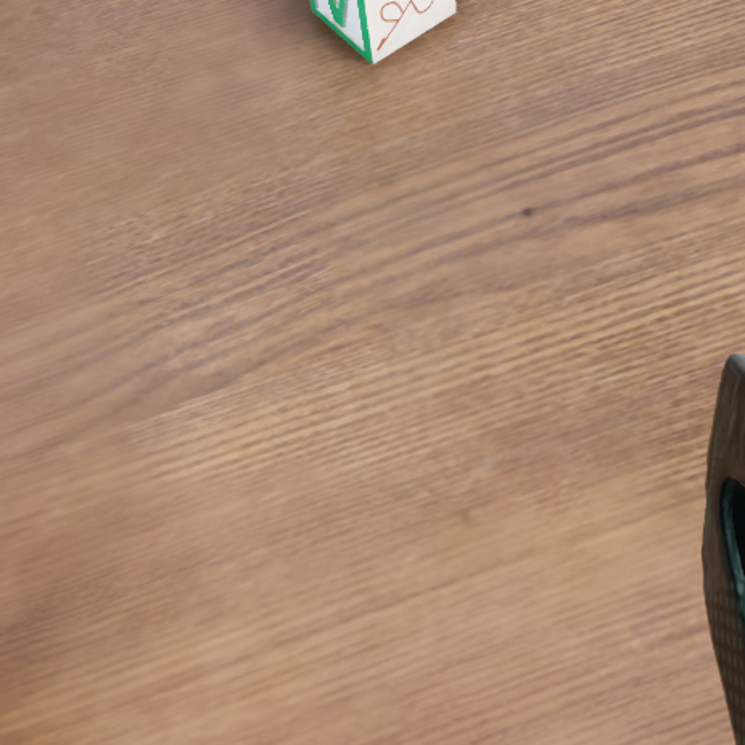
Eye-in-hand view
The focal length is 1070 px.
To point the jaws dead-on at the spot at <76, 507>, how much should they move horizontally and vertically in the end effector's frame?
left: 2.3 inches / down: 3.6 inches
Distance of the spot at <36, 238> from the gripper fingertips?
7.7 inches
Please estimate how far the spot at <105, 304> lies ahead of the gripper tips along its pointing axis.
5.9 inches
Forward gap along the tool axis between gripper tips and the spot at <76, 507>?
4.1 inches
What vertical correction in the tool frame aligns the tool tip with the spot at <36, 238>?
down: 2.2 inches
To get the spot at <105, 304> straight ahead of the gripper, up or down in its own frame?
down
